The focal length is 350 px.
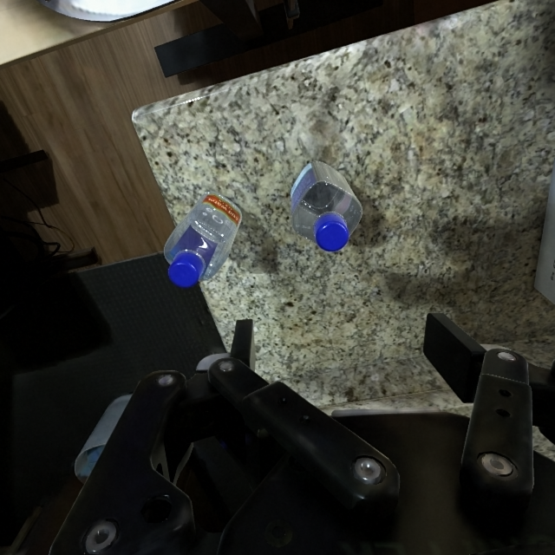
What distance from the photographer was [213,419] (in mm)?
110

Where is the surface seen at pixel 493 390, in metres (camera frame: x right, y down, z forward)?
(0.057, 0.030, 0.091)

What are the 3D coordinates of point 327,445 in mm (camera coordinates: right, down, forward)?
(11, 36, 74)

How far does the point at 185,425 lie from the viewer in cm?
10.7

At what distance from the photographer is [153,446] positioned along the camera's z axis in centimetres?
8.2

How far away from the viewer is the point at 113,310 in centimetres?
170.1

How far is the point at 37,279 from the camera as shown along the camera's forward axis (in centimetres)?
141.2

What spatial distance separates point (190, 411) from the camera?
10.6 centimetres

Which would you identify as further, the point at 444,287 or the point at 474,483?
the point at 444,287

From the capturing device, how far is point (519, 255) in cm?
50.8

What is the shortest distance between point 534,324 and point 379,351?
0.822ft

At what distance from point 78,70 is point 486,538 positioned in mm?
1570

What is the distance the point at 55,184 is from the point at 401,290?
145.7 centimetres

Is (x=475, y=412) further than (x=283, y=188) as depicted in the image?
No

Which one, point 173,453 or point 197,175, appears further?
point 197,175

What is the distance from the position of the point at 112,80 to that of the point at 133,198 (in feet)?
1.39

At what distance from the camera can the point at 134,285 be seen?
163.1 centimetres
